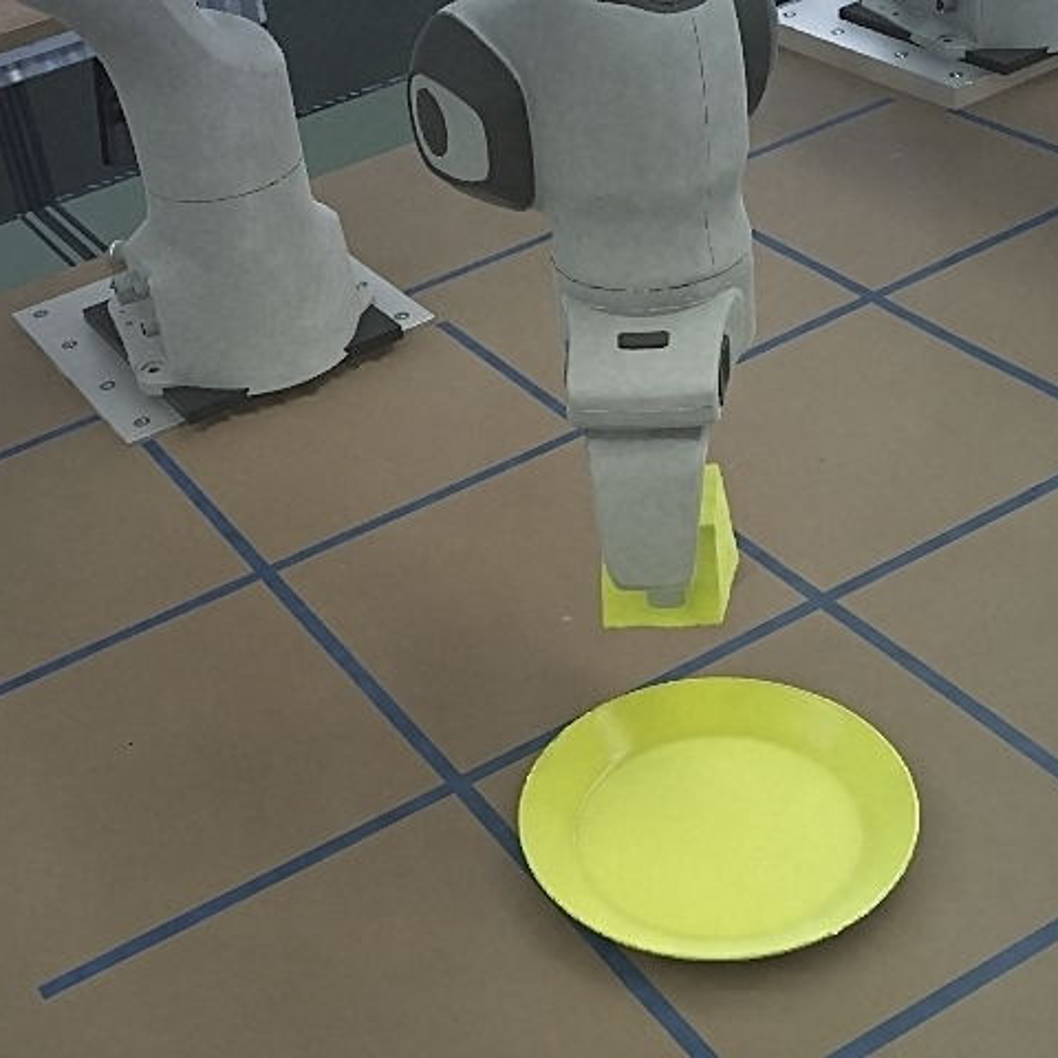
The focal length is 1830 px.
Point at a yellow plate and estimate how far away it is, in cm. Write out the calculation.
Location: (664, 869)
Opposite edges: (518, 819), (919, 819)
Apparent size = 919 − 518 = 401 px
Physical size ≈ 18.6 cm
Depth = focal length × physical size / apparent size = 1830 × 18.6 / 401 = 84.9 cm
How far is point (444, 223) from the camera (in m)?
1.47
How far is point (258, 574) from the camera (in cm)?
111.2
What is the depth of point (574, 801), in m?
0.90
